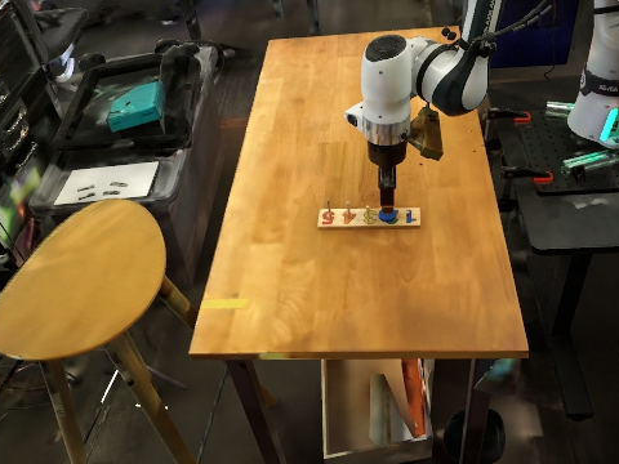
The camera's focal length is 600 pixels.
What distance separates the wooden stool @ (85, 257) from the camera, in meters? Approximately 1.27 m
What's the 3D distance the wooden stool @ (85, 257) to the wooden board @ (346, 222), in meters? Approximately 0.55 m
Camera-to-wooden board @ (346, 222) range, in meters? Approximately 1.27 m
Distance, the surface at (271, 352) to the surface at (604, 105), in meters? Approximately 0.84 m
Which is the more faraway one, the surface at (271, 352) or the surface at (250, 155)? The surface at (250, 155)
